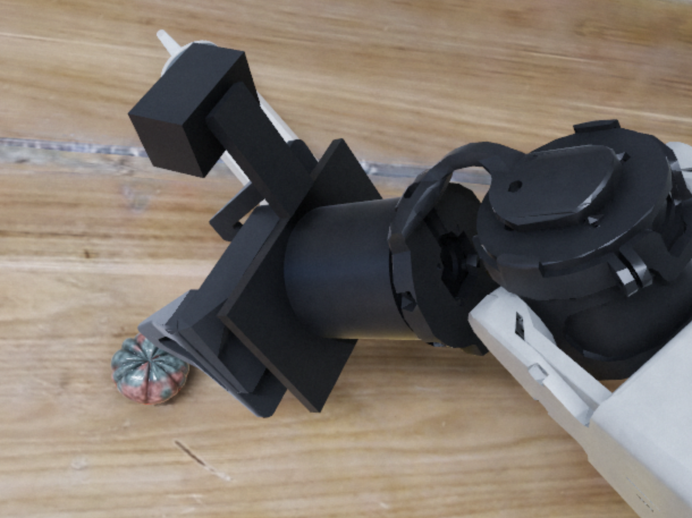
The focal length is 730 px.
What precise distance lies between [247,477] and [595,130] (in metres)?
0.28

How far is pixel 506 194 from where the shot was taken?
22.6 cm

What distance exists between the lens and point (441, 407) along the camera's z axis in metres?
0.46

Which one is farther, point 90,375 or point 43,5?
point 43,5

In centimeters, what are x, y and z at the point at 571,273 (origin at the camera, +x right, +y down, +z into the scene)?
(6.4, 0.4, 20.2)

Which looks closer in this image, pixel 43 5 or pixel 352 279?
pixel 352 279

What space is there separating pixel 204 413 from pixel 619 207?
0.29m

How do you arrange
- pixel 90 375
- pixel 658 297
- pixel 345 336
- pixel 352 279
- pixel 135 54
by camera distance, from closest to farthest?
pixel 658 297
pixel 352 279
pixel 345 336
pixel 90 375
pixel 135 54

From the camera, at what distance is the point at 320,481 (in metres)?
0.42

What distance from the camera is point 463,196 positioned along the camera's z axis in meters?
0.28

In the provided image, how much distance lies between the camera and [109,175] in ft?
1.59

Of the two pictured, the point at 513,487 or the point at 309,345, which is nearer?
the point at 309,345

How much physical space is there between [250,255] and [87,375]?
174 millimetres

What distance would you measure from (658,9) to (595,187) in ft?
1.88

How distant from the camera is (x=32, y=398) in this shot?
0.41 meters

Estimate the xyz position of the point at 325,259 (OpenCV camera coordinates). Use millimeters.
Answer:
(-8, 0, 282)

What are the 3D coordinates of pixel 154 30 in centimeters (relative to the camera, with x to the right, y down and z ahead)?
(-13.6, -16.4, 54.7)

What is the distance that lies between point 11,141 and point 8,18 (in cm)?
10.1

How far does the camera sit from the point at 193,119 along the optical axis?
252 millimetres

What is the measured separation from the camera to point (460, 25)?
2.025 ft

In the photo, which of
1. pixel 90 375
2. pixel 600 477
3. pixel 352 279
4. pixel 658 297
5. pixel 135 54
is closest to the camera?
pixel 658 297

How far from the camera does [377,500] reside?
16.56 inches

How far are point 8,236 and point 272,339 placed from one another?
0.24m
